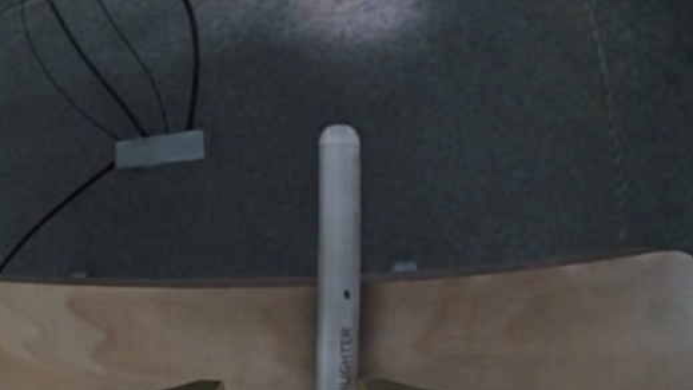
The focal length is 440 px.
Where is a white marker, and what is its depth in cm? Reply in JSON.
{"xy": [333, 273], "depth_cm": 12.3}
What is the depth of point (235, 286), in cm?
14.3
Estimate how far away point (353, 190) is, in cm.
12.4
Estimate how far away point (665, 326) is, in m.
0.109
